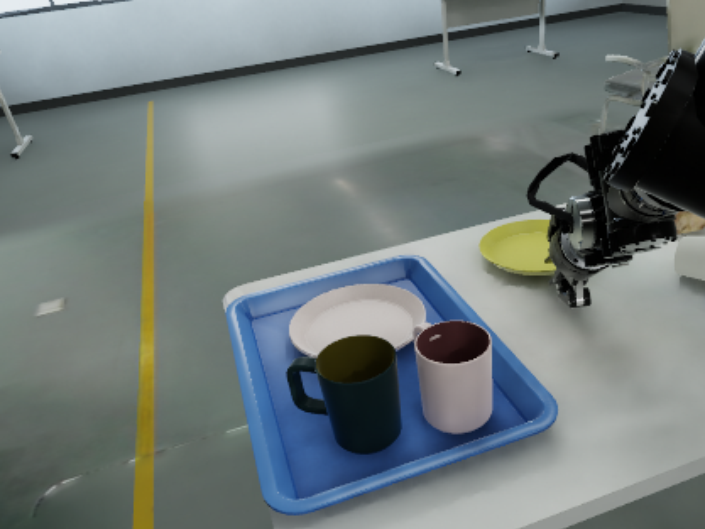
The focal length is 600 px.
1. Please report the distance between the lens and the pink mug located at x=450, y=387.
60.1cm
2. Guess the length of the pink mug located at x=450, y=387.
12.0cm
3. What's the camera depth reading for the dark green mug located at x=342, y=376?
65.2cm
4. How much is the width of the pink mug located at x=450, y=387?
7.5cm
